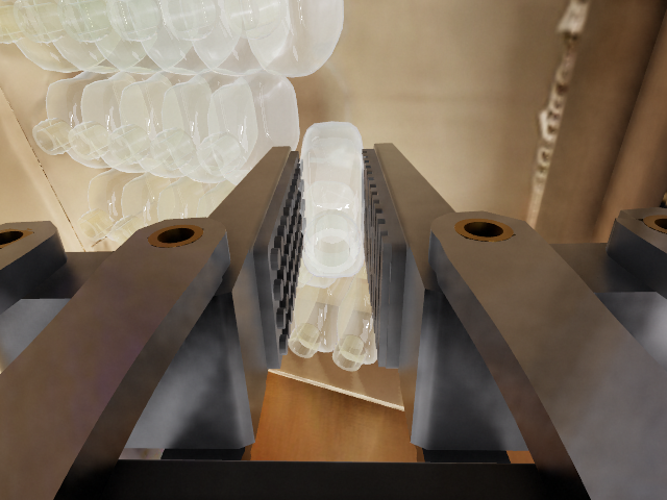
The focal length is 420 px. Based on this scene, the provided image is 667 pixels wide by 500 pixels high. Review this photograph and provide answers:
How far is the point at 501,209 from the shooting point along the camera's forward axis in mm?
156

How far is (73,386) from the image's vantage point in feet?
0.086

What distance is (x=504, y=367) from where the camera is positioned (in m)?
0.030

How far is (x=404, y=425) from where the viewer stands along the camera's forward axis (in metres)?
0.177

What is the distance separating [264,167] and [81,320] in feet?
0.194

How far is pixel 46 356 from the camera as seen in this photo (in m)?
0.029

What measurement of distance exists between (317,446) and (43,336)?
0.160 metres

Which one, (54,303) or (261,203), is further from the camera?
(261,203)

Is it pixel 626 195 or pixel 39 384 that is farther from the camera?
pixel 626 195

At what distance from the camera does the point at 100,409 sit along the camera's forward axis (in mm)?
24

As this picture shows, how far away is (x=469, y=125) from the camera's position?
0.470 ft

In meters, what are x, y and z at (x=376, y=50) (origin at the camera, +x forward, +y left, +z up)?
(0.140, -0.014, 0.066)

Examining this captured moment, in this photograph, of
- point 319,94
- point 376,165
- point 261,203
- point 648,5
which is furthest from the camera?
point 319,94

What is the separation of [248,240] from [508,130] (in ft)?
0.377

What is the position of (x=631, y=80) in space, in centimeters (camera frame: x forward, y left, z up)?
(12.1, -8.3, 4.7)

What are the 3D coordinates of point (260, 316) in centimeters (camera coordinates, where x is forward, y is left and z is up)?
(6.0, 1.1, -0.9)

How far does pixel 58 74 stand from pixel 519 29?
0.171 meters

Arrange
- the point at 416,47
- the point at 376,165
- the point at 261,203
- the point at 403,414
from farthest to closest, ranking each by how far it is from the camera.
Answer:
the point at 403,414 → the point at 416,47 → the point at 376,165 → the point at 261,203

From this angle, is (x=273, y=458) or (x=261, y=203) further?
(x=273, y=458)

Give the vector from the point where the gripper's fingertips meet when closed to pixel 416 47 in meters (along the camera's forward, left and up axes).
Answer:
(0.029, -0.027, 0.051)

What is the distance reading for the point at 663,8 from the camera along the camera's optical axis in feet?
0.361

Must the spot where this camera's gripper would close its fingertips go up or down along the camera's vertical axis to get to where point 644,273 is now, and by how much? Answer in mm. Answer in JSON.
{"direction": "down", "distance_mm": 16}

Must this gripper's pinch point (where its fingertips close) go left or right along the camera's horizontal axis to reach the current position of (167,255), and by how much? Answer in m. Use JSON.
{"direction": "left", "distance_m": 0.017}

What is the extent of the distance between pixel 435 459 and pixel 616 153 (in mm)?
122

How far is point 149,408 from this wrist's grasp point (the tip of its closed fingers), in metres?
0.068

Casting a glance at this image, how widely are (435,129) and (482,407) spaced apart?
11.6 centimetres

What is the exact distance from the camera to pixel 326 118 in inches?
6.31
